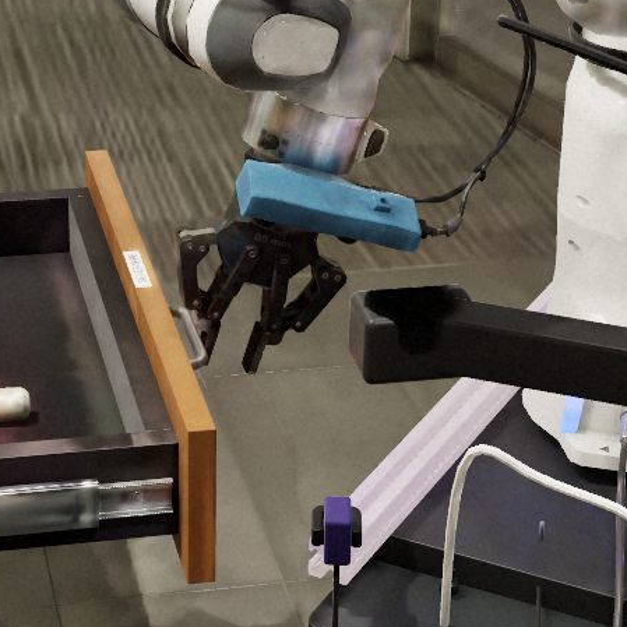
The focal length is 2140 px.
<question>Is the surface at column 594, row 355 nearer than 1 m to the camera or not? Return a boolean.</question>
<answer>true</answer>
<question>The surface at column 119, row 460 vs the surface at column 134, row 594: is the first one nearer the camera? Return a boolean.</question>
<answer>true</answer>
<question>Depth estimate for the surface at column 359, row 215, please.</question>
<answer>Roughly 1.53 m.</answer>
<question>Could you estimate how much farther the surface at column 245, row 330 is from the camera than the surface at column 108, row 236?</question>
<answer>It's 1.81 m farther away.</answer>
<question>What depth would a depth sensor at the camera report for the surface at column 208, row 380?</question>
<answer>About 3.35 m.</answer>
